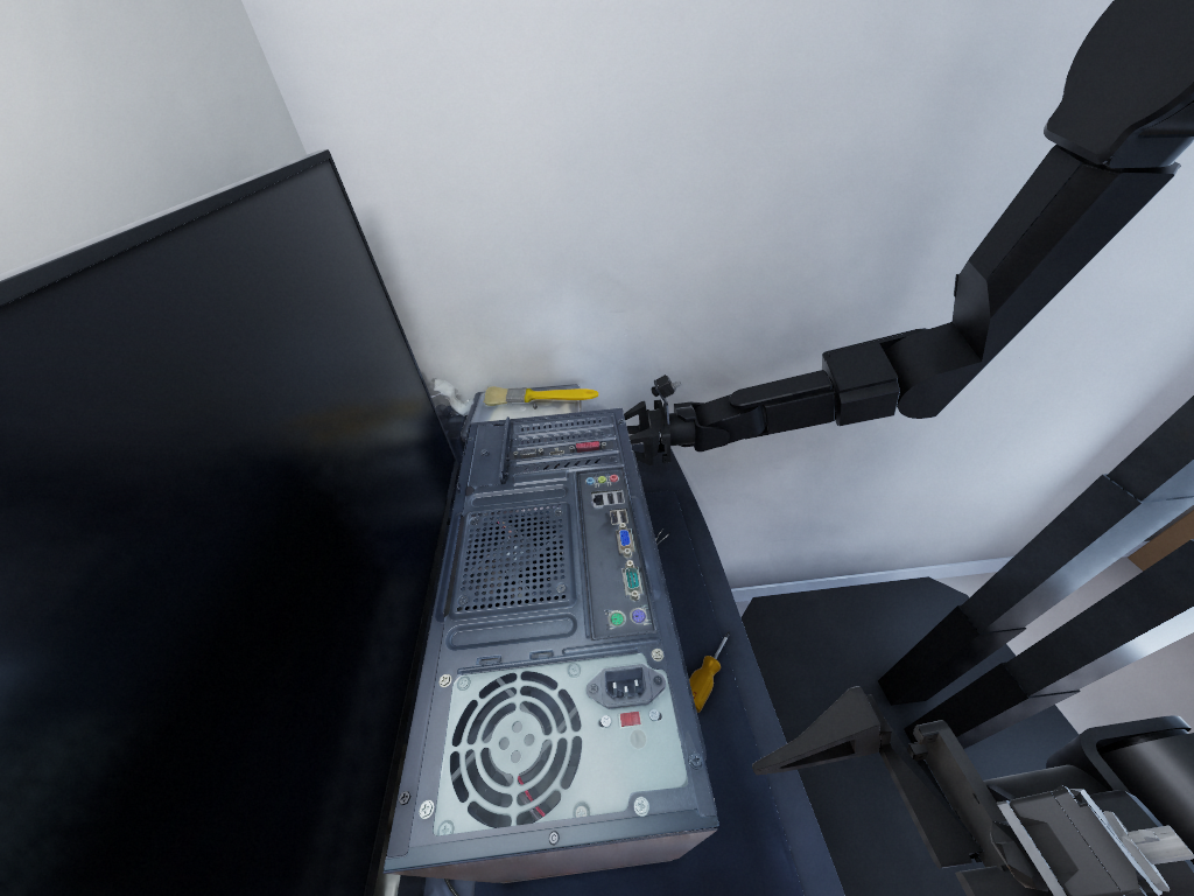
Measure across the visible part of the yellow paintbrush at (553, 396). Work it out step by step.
True size: about 19.2 cm
Endpoints: (485, 396), (598, 396)
Apparent size = 598 - 485 = 113 px
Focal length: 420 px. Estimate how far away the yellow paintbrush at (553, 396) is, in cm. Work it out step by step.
Depth = focal length * true size / apparent size = 420 * 19.2 / 113 = 71.4 cm
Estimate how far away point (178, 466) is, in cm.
22.5
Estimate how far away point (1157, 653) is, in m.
1.198
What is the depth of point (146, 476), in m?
0.208
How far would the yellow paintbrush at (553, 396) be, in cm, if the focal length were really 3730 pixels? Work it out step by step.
Depth = focal length * true size / apparent size = 3730 * 19.2 / 113 = 633.8 cm
